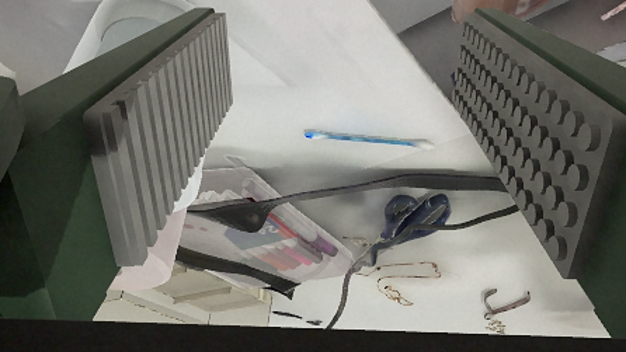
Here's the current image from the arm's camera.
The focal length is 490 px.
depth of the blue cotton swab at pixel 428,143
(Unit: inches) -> 12.2 inches
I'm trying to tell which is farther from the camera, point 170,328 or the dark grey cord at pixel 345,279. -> the dark grey cord at pixel 345,279
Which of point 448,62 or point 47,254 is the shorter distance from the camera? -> point 47,254
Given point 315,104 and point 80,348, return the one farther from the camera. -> point 315,104
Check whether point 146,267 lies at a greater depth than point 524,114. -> yes
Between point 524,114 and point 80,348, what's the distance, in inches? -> 2.7 inches
